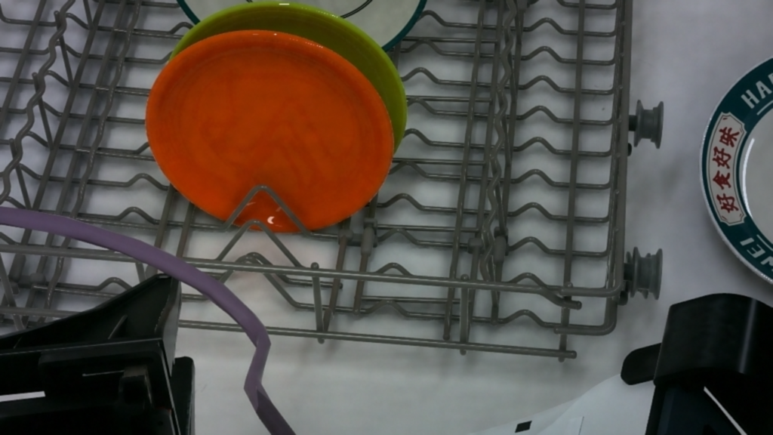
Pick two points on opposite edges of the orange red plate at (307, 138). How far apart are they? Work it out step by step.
True size ≈ 15.2 cm
Opposite edges: (145, 114), (394, 142)
Size in pixels = sqrt((394 - 145)^2 + (142 - 114)^2) = 251 px
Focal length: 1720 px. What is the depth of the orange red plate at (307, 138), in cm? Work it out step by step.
Depth = focal length * true size / size in pixels = 1720 * 15.2 / 251 = 104.2 cm
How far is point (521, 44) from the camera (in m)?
1.19
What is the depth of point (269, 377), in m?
1.02
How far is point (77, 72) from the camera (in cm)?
117.8
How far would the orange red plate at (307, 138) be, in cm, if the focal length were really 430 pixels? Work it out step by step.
Depth = focal length * true size / size in pixels = 430 * 15.2 / 251 = 26.0 cm
